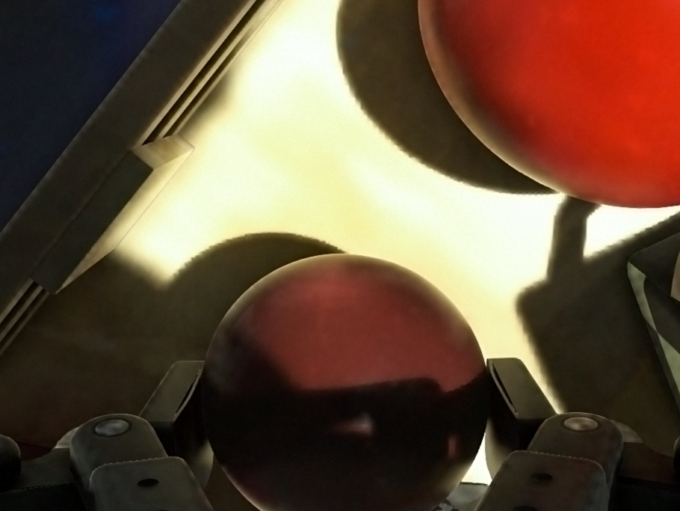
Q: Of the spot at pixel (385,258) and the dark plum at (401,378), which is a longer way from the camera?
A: spot at pixel (385,258)
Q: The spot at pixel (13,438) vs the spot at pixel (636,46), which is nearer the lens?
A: spot at pixel (636,46)
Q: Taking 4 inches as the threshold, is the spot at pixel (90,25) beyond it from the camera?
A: Yes.
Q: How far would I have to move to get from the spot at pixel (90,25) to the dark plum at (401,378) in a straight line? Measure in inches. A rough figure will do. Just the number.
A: 5
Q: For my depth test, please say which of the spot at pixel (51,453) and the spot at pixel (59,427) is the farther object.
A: spot at pixel (59,427)
